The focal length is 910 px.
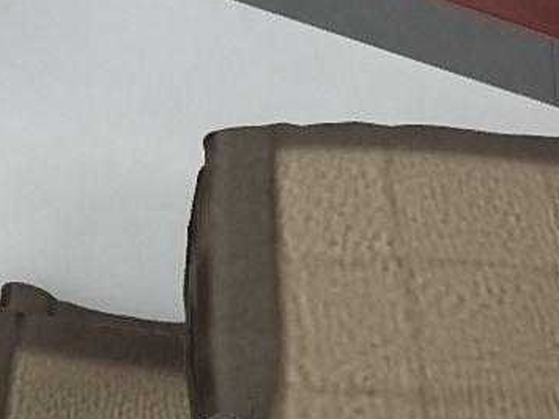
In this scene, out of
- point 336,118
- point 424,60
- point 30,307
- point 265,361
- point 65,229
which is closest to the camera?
point 265,361

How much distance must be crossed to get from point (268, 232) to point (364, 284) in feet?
0.074

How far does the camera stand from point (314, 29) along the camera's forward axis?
17.38 inches

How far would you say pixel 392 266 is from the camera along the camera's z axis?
17.7cm

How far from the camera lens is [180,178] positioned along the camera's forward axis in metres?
0.348

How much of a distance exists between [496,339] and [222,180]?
0.210 ft

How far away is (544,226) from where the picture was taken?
189 millimetres

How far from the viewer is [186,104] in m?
0.377

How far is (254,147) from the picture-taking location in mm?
199

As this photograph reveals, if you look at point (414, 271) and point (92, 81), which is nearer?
point (414, 271)

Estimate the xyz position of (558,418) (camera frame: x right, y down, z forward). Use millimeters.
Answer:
(47, 36, 158)

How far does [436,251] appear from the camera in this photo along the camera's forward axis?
0.592 ft

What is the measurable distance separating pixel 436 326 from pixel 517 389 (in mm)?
18

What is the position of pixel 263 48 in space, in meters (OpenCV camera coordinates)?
(-0.007, -0.075, 0.419)

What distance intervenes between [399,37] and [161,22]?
1.596 meters

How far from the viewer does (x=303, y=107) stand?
398 mm

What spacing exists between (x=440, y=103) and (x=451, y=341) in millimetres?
278

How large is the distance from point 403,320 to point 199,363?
0.038m

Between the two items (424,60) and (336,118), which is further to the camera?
(424,60)

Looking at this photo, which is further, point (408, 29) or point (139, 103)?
point (408, 29)

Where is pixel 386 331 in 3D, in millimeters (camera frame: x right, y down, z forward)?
(19, 22, 166)

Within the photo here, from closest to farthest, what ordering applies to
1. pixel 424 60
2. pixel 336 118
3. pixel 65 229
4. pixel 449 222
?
pixel 449 222 → pixel 65 229 → pixel 336 118 → pixel 424 60

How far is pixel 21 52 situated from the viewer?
36.9cm
